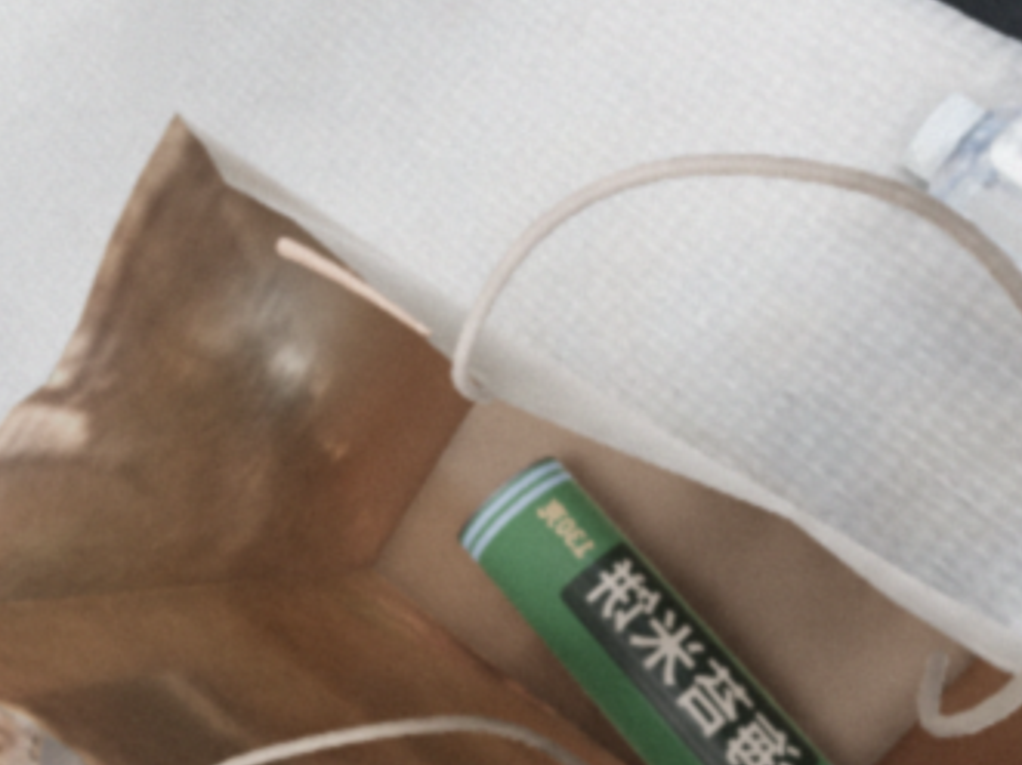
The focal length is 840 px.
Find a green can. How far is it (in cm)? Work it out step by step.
Location: (714, 717)
Edge pixels: (607, 718), (706, 628)
Apparent size = √((706 − 607)² + (718 − 628)²) = 134 px
Real size ≈ 6.1 cm
Depth = focal length × real size / apparent size = 840 × 6.1 / 134 = 38.2 cm
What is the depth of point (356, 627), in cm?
38.4
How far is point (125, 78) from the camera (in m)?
0.546
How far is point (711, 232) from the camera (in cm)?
43.4
